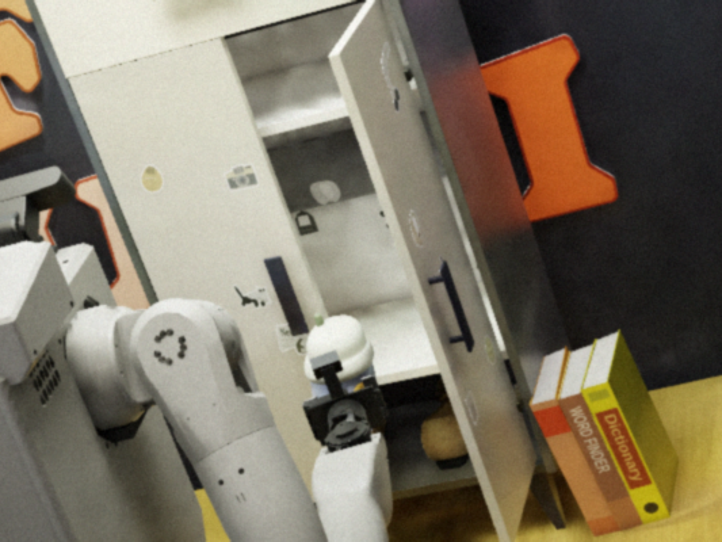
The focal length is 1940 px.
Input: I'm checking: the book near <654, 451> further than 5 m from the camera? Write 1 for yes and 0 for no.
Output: 0
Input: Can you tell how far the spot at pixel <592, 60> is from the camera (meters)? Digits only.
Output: 3.29
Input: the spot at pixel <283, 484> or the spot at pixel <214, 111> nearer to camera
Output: spot at pixel <283, 484>
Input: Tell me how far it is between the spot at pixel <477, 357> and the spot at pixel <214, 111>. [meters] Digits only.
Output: 0.54
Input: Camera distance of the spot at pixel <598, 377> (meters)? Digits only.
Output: 3.02
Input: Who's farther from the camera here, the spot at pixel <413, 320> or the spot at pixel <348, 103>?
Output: spot at pixel <413, 320>
